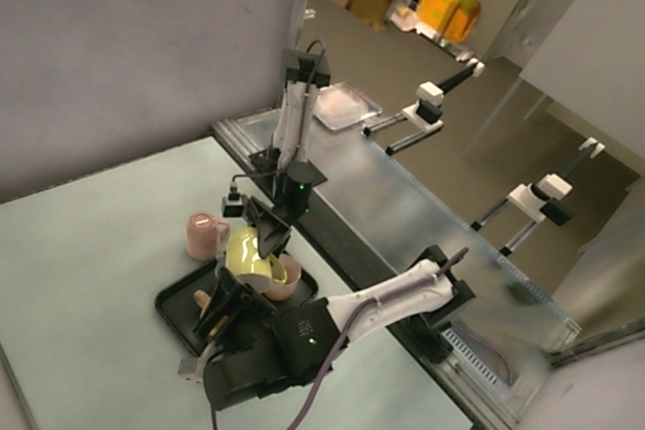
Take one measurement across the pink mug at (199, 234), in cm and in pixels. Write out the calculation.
Actual size ≈ 9.2 cm
Edges: (186, 229), (219, 244)
Size in pixels = √((219 - 186)² + (244 - 229)²) = 36 px
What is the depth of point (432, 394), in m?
0.81
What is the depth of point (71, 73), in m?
0.78
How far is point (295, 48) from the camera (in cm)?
113.1
